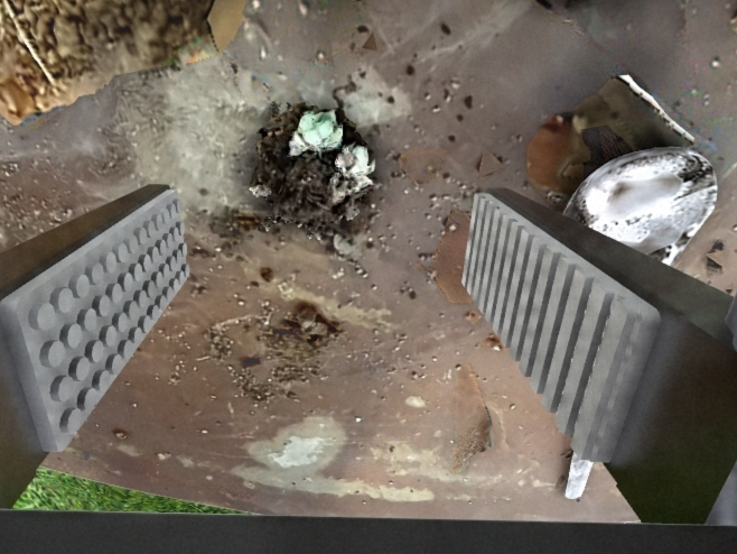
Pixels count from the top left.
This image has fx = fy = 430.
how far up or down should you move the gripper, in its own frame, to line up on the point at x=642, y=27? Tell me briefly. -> Shift 2.0 inches up.
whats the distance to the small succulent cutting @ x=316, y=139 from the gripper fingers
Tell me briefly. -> 2.6 inches, roughly.
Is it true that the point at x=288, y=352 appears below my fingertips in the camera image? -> Yes.
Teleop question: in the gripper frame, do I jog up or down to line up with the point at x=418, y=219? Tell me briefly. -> You'd move down.
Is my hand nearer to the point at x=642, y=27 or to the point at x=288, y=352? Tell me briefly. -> The point at x=288, y=352, it's closer.
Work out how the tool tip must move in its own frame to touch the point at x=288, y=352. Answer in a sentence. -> It's 0.8 inches left, 3.7 inches down and 3.4 inches forward in the gripper's frame.
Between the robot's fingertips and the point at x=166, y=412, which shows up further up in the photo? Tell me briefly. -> The robot's fingertips are further up in the photo.
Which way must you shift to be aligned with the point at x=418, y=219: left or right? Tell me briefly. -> Looks like right.
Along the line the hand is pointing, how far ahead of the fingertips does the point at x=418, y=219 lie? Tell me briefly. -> Looks like 3.3 inches.
